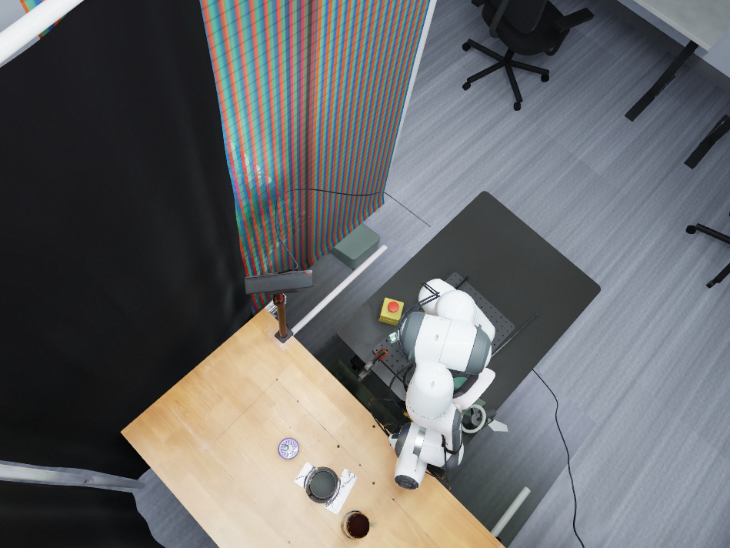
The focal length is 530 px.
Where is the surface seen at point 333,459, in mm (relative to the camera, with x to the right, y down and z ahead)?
(-100, 592, 1716)

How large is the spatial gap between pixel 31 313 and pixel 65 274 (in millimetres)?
98

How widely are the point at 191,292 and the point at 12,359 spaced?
23.65 inches

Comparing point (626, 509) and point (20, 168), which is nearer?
point (20, 168)

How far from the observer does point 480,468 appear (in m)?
2.591

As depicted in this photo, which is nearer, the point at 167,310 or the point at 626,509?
the point at 167,310

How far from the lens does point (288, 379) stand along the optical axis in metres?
1.802

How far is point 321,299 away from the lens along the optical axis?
2.852 metres

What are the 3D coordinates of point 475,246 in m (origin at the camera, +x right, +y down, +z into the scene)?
(0.441, -0.109, 2.112)

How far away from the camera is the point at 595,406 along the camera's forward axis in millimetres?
2783

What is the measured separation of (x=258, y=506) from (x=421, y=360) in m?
0.787

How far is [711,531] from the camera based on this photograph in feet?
8.512

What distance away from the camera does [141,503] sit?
7.768 feet

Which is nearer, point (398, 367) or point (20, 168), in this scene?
point (20, 168)

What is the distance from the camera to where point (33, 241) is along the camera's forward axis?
93.1cm

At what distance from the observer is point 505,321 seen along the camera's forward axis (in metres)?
1.981

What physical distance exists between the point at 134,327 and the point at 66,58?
83.0 centimetres

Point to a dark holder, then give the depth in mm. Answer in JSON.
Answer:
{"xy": [317, 487], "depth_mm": 1673}
